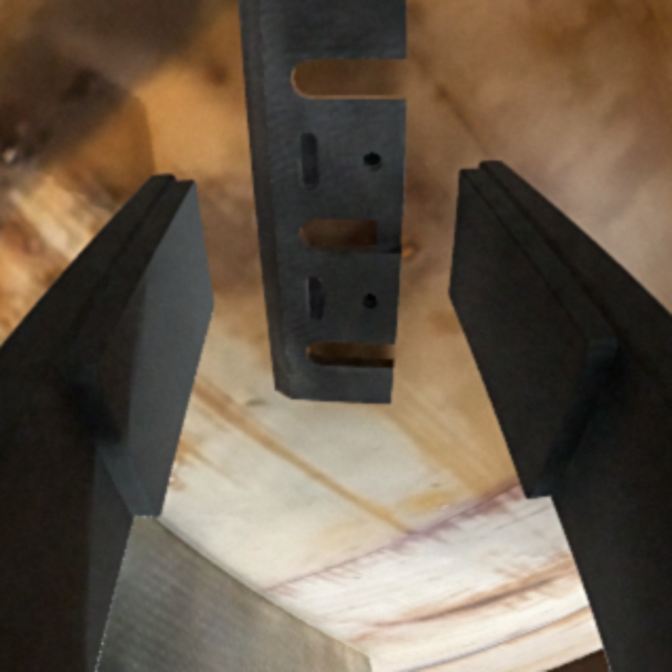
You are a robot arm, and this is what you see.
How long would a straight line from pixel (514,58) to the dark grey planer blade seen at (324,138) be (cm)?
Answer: about 3.6 cm
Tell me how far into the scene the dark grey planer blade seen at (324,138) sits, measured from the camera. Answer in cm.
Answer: about 7.6 cm
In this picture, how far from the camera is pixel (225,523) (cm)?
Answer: about 15.7 cm
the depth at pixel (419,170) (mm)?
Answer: about 85 mm
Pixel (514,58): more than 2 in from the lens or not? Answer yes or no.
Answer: yes
